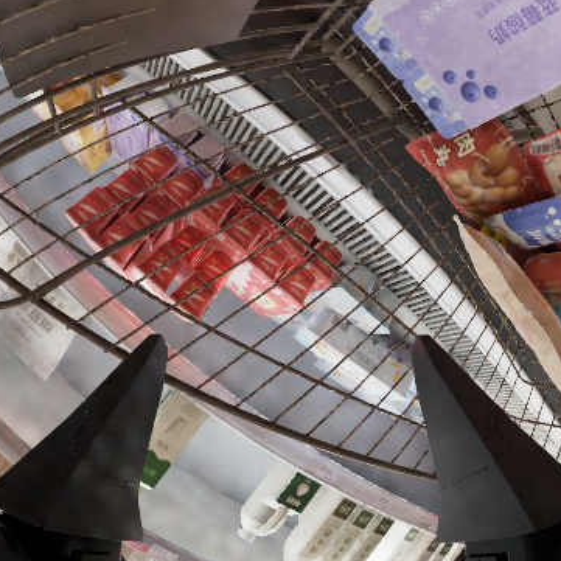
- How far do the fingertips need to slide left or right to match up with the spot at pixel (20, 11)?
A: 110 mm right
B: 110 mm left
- B
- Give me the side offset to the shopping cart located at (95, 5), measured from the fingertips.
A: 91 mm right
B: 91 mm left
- B
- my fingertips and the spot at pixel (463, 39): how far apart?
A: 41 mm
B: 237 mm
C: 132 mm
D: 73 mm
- B
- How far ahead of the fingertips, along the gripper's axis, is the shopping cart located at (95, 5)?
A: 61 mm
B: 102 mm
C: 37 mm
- B
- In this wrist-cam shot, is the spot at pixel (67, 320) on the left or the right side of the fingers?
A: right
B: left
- B
